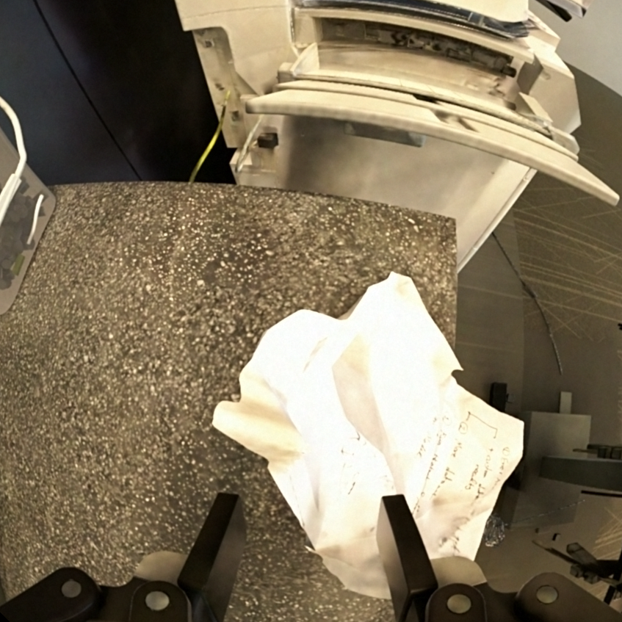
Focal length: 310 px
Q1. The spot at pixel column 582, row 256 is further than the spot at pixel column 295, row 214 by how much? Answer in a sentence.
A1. The difference in camera distance, the spot at pixel column 582, row 256 minus the spot at pixel column 295, row 214, is 90.2cm.

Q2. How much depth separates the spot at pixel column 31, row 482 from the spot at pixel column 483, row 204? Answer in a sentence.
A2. The difference in camera distance, the spot at pixel column 483, row 204 minus the spot at pixel column 31, row 482, is 43.3cm.

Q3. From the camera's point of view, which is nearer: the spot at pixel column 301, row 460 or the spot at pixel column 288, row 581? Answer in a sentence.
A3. Weighing the spot at pixel column 301, row 460 against the spot at pixel column 288, row 581 for camera distance, the nearer is the spot at pixel column 301, row 460.

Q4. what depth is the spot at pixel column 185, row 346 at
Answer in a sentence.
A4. The range from the camera to the spot at pixel column 185, row 346 is 19.0cm.

